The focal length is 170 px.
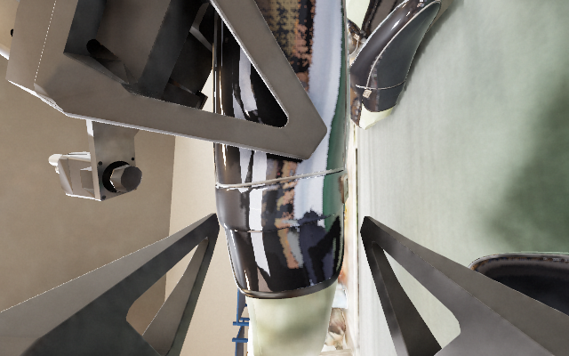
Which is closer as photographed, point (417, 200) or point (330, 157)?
point (330, 157)

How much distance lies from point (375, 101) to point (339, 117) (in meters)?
0.301

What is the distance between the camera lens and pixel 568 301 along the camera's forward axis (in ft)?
0.241

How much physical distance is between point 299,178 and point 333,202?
0.070ft

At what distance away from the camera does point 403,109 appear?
317mm

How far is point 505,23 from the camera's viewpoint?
0.546 feet

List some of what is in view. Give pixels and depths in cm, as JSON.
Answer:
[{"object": "shoe", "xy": [387, 68], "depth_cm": 27.4}]

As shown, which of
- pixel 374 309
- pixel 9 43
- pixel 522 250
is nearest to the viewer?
pixel 9 43

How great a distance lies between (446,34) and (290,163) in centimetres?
32.9

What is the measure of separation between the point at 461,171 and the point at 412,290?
0.685ft

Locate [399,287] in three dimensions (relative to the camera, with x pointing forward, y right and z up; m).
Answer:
(0.083, 0.056, -0.053)

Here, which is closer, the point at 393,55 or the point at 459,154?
the point at 459,154

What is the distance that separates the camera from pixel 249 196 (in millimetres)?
65

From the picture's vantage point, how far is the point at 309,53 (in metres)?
0.073

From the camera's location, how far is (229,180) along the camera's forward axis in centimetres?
7.0

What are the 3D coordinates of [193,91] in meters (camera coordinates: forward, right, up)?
(0.136, -0.073, 0.069)

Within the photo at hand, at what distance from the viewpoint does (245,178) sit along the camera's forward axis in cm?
6.8

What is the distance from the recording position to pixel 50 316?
0.038 metres
